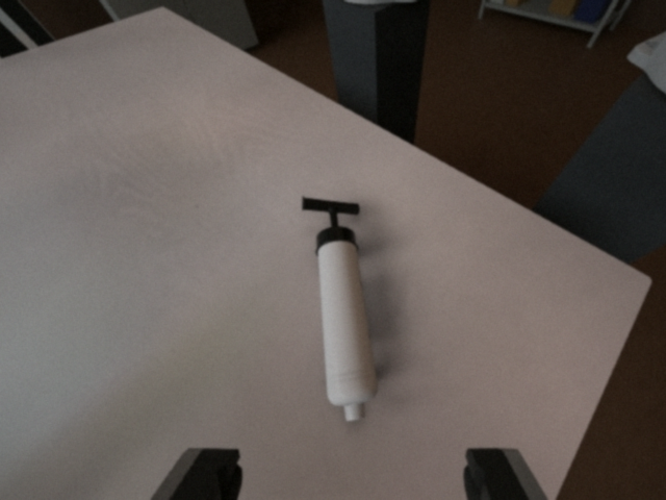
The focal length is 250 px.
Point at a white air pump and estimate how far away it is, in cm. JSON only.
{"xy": [357, 363], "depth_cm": 16.4}
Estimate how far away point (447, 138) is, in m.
1.502
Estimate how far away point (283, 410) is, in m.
0.182
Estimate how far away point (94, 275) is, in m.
0.253
